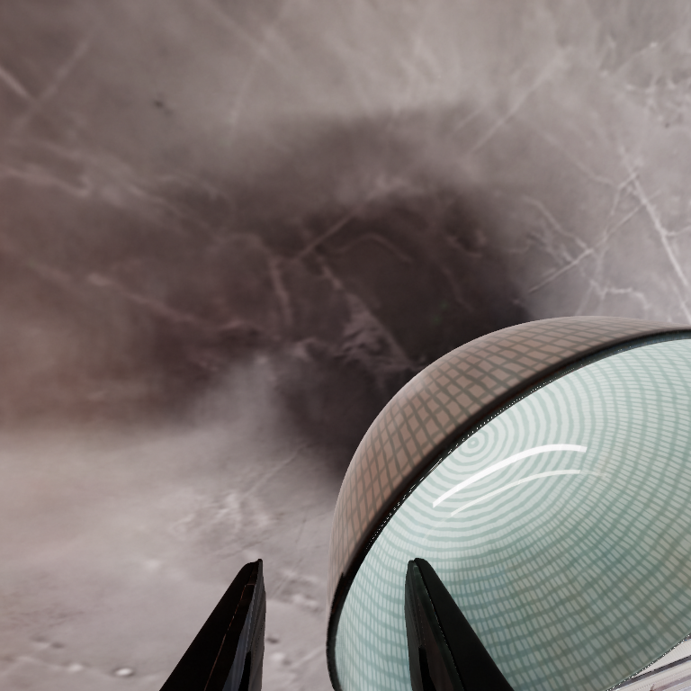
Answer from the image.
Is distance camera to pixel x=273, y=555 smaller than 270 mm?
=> yes
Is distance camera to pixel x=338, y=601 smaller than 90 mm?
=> yes
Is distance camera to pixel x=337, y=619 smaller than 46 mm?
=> no
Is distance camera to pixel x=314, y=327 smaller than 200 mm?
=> yes
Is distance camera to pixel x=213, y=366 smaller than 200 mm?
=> yes
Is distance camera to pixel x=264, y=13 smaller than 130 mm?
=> yes
